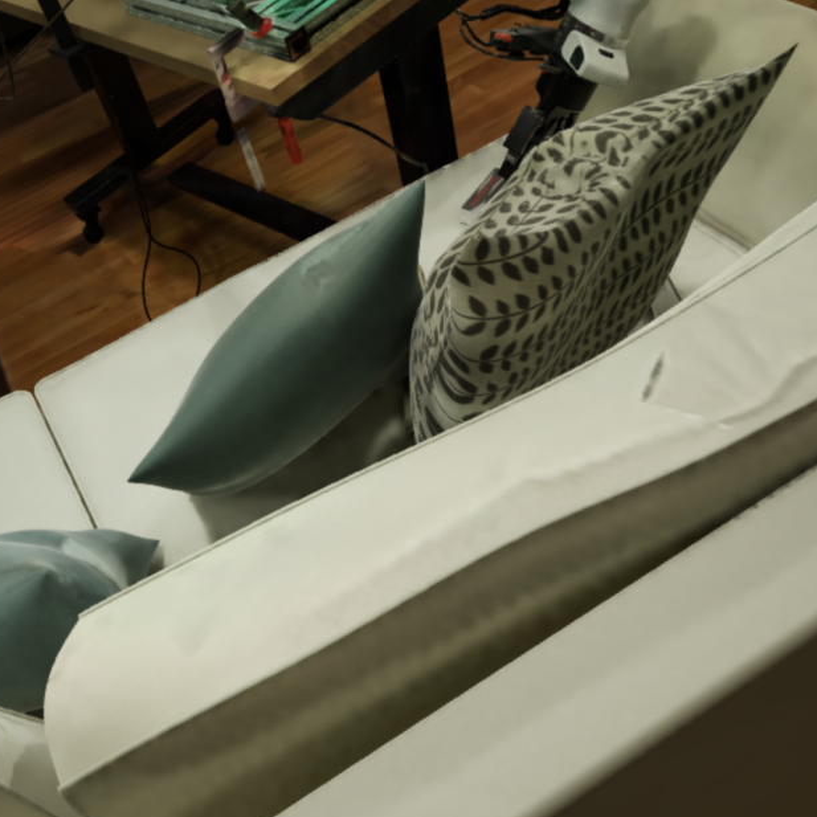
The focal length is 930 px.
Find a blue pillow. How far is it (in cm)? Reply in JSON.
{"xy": [297, 334], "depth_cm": 89.9}
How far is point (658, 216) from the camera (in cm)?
89.4
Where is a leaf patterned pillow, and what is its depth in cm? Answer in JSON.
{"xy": [495, 298], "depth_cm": 74.7}
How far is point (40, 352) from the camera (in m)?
2.254
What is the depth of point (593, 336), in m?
0.945
